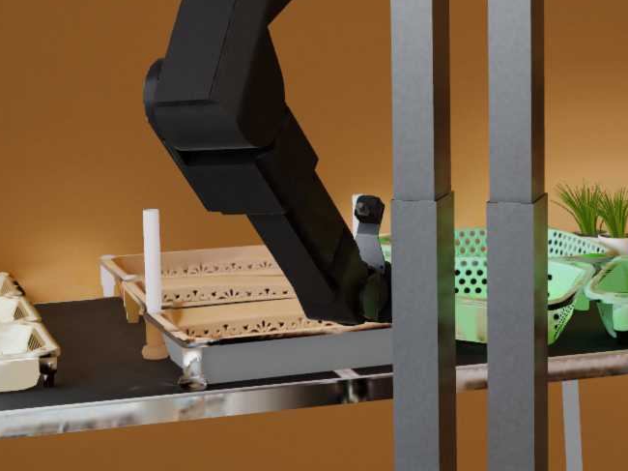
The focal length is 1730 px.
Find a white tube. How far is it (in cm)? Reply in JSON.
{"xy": [155, 264], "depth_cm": 208.9}
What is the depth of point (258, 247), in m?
2.558
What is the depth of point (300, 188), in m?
1.681
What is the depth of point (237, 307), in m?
2.143
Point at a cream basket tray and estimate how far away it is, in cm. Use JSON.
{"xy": [25, 313], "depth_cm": 218.3}
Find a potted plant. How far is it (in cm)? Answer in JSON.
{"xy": [624, 245], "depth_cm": 253.4}
